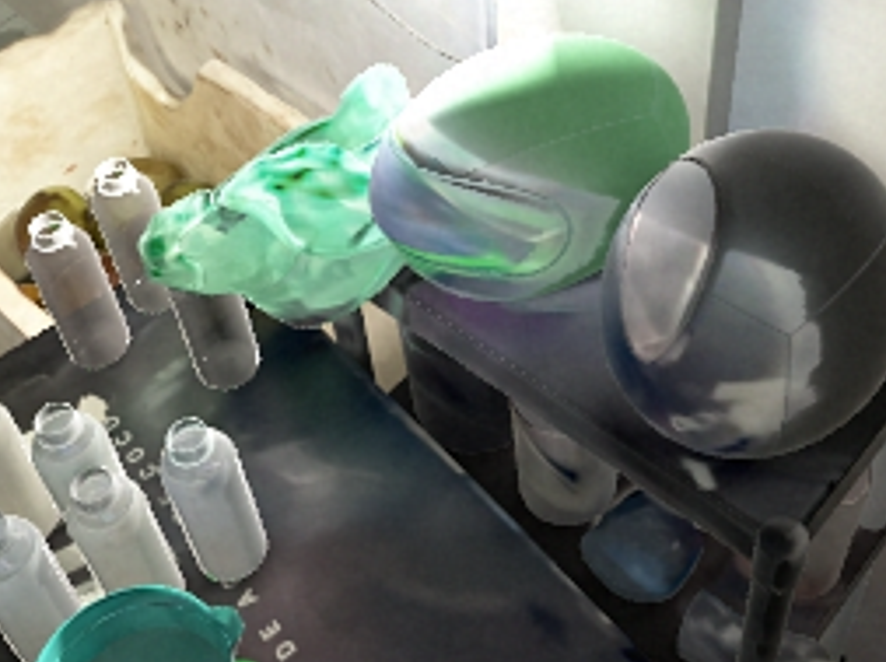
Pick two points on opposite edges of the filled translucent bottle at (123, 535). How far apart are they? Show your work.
Real span ~ 6.7 cm
Edge pixels: (82, 556), (157, 519)
Span in the image = sqrt((157 - 82)**2 + (556 - 519)**2) = 84 px
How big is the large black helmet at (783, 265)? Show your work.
Real span ~ 26.3 cm
Edge pixels: (637, 412), (874, 175)
Span in the image = sqrt((874 - 637)**2 + (412 - 175)**2) = 335 px
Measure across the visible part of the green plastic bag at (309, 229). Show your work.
Real span ~ 17.5 cm
Edge pixels: (259, 154), (360, 304)
Span in the image = sqrt((360 - 259)**2 + (304 - 154)**2) = 181 px
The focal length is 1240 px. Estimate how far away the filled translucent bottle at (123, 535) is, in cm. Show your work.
Distance = focal length * real span / span in the image = 1240 * 6.7 / 84 = 98.9 cm
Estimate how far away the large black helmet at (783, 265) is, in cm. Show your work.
Distance = focal length * real span / span in the image = 1240 * 26.3 / 335 = 97.3 cm
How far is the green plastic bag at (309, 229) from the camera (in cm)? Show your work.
Distance = focal length * real span / span in the image = 1240 * 17.5 / 181 = 119.9 cm
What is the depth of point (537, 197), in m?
1.040
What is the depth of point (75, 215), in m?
2.111
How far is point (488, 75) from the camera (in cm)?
104.4
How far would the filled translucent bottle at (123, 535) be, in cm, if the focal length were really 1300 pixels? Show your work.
Distance = focal length * real span / span in the image = 1300 * 6.7 / 84 = 103.7 cm
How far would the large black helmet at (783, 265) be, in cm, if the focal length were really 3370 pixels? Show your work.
Distance = focal length * real span / span in the image = 3370 * 26.3 / 335 = 264.6 cm
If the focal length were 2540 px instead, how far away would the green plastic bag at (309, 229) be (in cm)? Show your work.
Distance = focal length * real span / span in the image = 2540 * 17.5 / 181 = 245.6 cm
